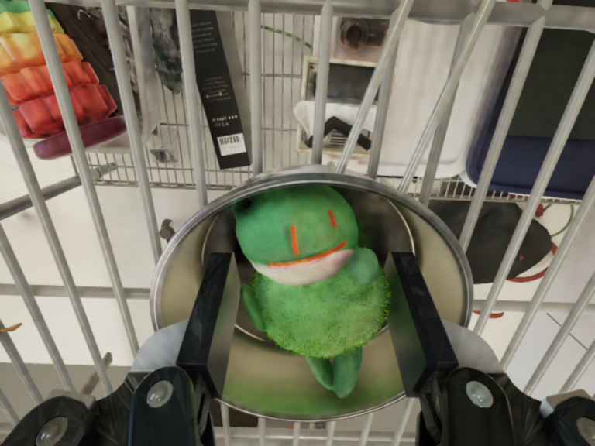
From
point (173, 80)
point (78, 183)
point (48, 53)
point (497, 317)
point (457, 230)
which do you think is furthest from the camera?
point (497, 317)

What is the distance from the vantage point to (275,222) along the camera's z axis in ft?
0.242

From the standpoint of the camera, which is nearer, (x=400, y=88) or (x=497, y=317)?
(x=400, y=88)

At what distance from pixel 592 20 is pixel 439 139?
48 millimetres

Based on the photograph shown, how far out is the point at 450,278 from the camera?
8.8 cm

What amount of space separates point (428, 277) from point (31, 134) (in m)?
0.581

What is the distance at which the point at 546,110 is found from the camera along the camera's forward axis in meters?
0.446

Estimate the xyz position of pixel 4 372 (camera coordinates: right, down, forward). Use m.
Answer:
(-1.230, 0.626, 1.192)

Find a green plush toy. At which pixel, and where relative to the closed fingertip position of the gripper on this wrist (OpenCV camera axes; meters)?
(304, 269), offset (-0.003, -0.002, -0.029)

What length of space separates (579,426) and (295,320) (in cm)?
6.2

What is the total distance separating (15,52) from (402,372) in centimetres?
58.1

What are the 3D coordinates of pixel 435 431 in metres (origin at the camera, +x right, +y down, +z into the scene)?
(0.033, 0.050, 0.068)

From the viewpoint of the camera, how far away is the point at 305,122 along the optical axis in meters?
0.421

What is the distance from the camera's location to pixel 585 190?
1.687ft

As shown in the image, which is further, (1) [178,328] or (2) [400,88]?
(2) [400,88]

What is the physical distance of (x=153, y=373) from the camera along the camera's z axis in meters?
0.062

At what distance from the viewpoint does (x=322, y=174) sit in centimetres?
6.7

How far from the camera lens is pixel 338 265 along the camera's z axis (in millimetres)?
78
